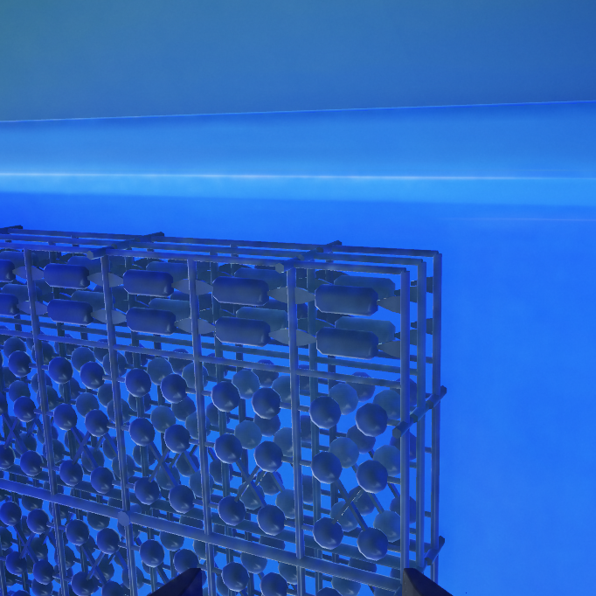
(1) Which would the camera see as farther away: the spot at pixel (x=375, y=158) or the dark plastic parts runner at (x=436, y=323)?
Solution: Probably the dark plastic parts runner at (x=436, y=323).
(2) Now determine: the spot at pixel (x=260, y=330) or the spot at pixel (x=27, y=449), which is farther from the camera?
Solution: The spot at pixel (x=27, y=449) is the farther one.
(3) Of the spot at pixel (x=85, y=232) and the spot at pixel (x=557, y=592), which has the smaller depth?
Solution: The spot at pixel (x=557, y=592), by the look of it.
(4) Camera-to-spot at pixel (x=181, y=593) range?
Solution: 15.1 cm, roughly.
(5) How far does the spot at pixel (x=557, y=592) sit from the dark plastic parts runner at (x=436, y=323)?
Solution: About 8.2 cm, straight-line.
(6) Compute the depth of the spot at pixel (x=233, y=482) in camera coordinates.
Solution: 25.1 cm or so.
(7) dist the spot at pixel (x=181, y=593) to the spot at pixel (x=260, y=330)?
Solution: 7.2 cm or so.
